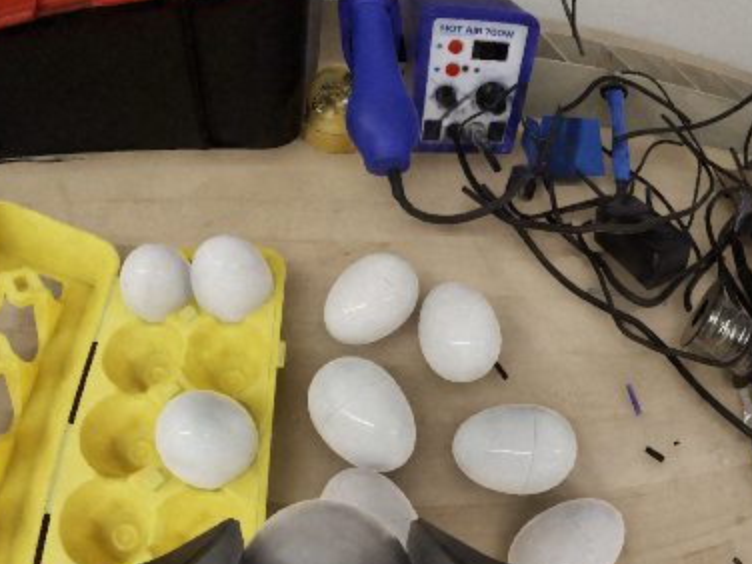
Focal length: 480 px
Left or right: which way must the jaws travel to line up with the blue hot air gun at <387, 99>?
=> right
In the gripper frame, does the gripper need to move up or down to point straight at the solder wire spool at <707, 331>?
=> down
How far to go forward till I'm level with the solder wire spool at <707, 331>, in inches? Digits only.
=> 5.4
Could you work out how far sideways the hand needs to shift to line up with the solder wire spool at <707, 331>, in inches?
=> right by 9.7
